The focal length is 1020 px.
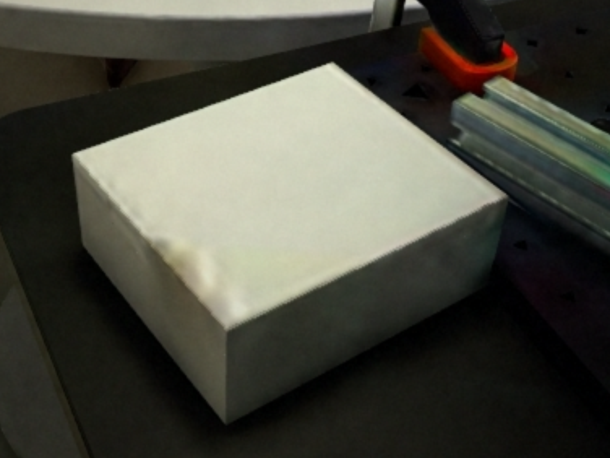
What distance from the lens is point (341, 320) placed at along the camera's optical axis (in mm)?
291

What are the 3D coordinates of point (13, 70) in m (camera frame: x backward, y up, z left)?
(-1.780, 0.276, 0.508)

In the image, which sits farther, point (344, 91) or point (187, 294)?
point (344, 91)

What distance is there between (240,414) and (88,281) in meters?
0.07

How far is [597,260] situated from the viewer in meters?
0.33

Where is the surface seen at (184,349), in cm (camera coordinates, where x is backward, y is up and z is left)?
(-29.2, -3.5, 3.5)

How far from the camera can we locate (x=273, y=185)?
0.31 metres

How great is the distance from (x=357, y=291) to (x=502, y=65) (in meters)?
0.15

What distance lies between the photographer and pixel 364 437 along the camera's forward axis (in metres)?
0.29

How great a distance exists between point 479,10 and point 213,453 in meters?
0.21

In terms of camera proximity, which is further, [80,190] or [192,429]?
[80,190]

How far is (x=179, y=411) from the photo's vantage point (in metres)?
0.29

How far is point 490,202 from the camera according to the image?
1.004ft

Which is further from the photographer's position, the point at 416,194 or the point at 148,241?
the point at 416,194

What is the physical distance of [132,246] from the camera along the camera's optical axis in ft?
0.97

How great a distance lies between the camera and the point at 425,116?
0.38m

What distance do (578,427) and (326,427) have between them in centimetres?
7.2
